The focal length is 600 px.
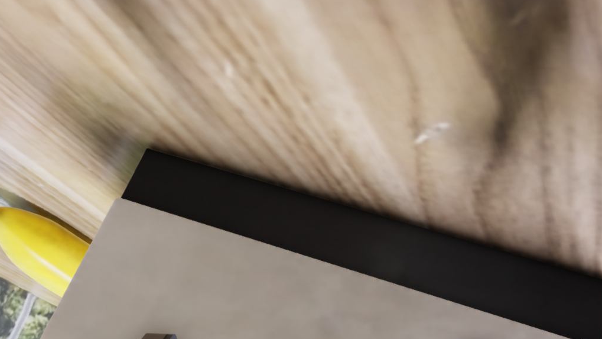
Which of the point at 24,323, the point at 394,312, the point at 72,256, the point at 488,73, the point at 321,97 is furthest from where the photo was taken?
the point at 24,323

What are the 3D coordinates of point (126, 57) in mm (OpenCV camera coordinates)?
(-48, -31, 164)

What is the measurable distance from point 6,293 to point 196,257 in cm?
53.2

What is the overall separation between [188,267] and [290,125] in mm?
57

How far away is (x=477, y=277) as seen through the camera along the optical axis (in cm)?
18.5

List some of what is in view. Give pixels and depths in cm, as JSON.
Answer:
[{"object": "yellow banana", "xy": [51, 264], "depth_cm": 32.9}]

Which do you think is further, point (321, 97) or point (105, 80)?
point (105, 80)

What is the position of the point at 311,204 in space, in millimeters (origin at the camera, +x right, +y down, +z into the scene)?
(4, 12, 198)

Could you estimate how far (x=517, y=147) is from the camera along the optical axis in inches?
5.60

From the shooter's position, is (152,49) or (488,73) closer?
(488,73)

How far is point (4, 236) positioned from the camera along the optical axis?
317 millimetres

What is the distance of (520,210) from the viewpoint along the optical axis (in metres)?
0.166

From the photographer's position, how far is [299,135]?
17.0 cm

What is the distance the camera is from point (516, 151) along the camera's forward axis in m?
0.144

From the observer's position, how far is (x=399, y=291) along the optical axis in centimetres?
18.1

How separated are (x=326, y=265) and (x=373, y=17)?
0.089 metres

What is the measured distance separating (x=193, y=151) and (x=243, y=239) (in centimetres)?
3.6

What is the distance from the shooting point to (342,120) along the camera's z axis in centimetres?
15.6
